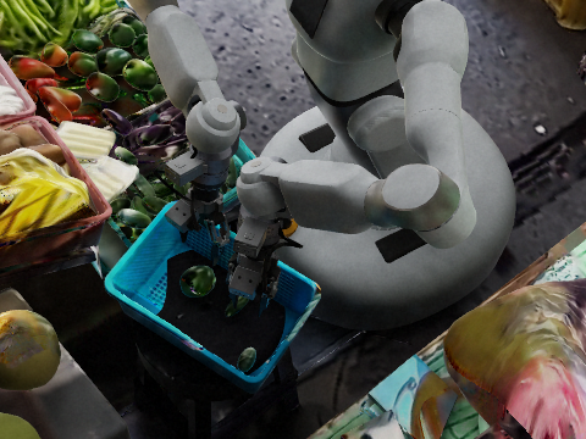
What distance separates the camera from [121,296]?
2.250m

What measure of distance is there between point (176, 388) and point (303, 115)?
851 mm

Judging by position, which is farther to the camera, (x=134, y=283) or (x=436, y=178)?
(x=134, y=283)

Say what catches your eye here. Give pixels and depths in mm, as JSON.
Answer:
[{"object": "blue basket", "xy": [128, 277], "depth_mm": 2326}, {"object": "dark round stand", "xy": [164, 365], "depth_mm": 2302}, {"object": "green pumpkin", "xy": [29, 339], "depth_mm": 1949}]

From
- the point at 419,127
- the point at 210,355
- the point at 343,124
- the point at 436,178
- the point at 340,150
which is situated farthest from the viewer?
the point at 340,150

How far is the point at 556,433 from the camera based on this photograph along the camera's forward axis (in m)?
1.758

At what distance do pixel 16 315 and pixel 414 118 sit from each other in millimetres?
723

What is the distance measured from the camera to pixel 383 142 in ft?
7.697

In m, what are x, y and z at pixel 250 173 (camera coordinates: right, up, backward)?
(-0.069, 0.075, -1.979)

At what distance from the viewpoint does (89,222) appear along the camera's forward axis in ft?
7.486

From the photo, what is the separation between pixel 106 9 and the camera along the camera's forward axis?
2770 mm

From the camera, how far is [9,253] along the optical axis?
7.231 feet

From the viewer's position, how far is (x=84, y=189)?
7.549 feet

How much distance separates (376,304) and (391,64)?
0.662m

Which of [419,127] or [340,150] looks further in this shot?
[340,150]

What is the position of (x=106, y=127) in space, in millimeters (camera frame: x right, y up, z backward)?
(-398, 197, -2581)

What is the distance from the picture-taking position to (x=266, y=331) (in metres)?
2.346

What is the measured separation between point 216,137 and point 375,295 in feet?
2.376
